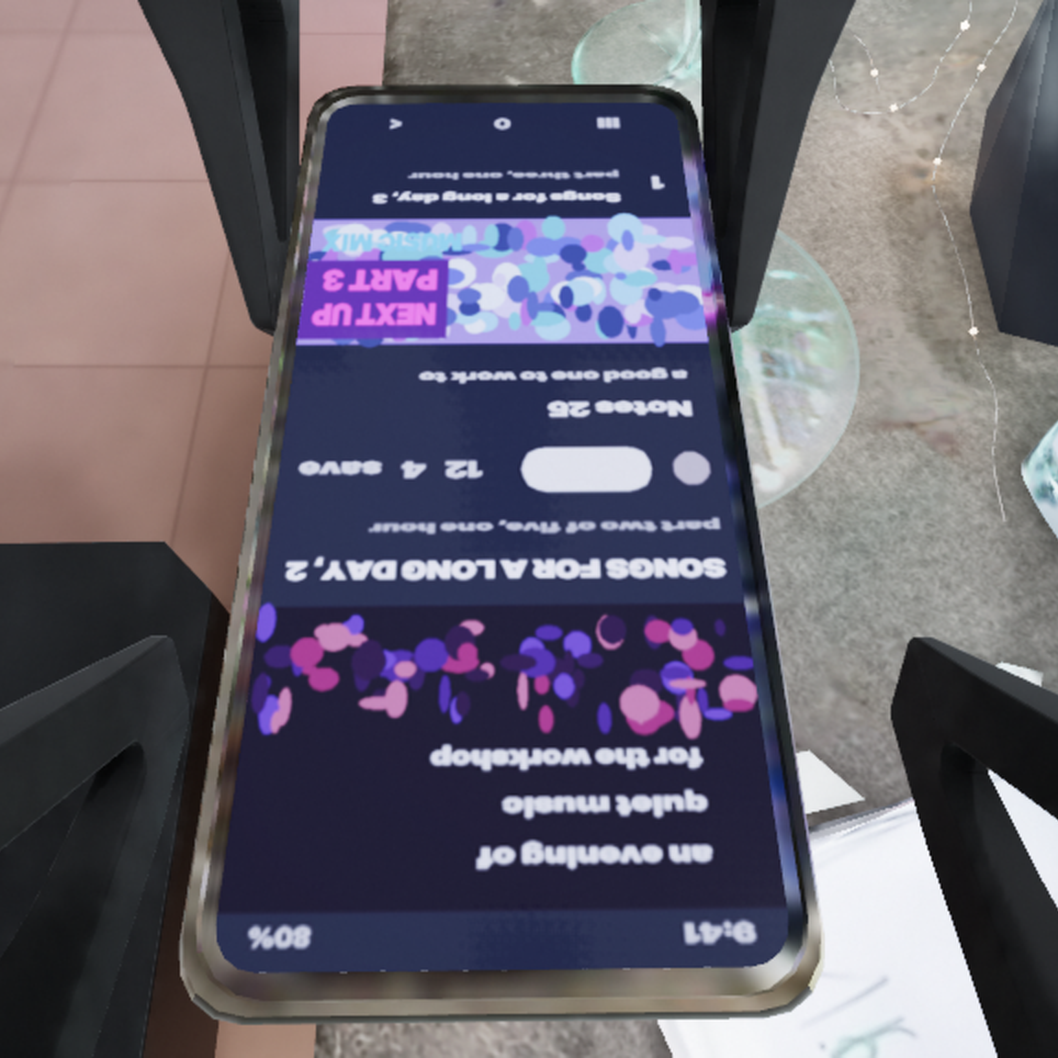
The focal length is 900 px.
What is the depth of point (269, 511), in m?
0.126
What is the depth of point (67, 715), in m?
0.094
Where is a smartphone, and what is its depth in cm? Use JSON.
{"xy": [590, 656], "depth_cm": 11.6}
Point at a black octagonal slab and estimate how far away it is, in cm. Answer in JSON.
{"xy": [1046, 226], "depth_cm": 39.7}
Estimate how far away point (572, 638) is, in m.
0.117
